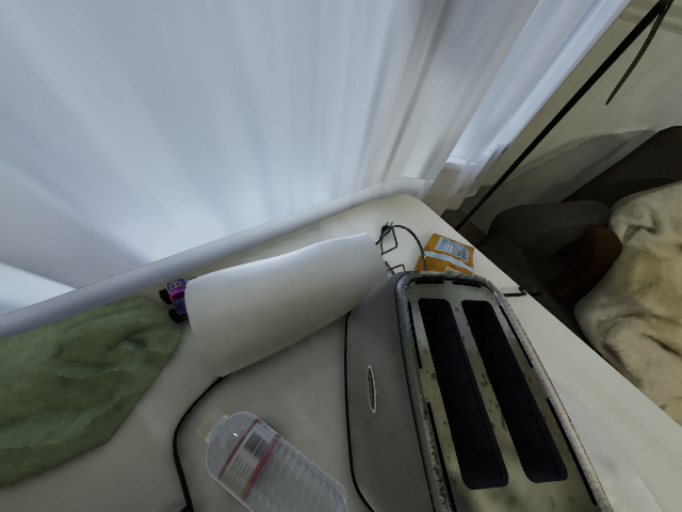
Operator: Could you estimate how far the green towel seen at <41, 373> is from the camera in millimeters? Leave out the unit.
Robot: 236
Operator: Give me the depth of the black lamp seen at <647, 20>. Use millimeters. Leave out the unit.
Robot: 449
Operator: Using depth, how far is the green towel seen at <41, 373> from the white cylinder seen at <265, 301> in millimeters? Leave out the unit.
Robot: 274
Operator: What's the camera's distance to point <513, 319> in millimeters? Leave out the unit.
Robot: 203
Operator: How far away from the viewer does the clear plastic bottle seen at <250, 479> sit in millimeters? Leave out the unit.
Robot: 200
